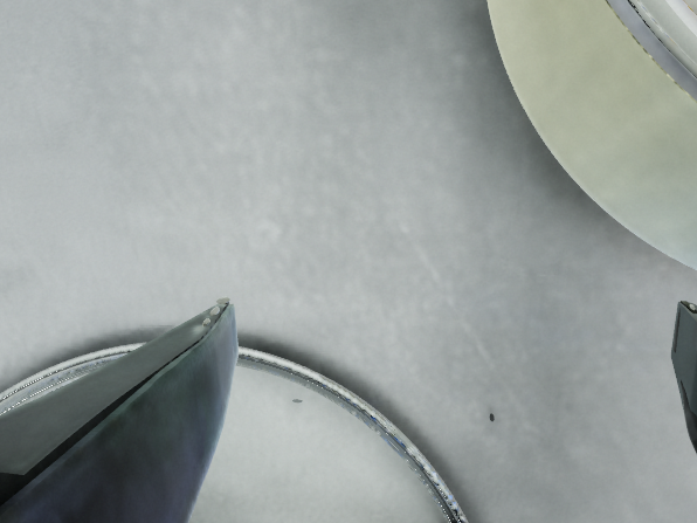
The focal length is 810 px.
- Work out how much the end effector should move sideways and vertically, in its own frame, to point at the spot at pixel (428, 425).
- left by 0.6 cm, then down by 11.3 cm
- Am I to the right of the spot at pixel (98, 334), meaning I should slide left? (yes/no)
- yes
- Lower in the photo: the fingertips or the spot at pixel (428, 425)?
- the spot at pixel (428, 425)
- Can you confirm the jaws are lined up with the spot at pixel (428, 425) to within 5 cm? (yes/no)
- no
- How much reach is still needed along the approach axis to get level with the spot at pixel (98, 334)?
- about 14.4 cm
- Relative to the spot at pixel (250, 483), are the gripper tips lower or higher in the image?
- higher
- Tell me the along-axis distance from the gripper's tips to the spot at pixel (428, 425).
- about 12.5 cm
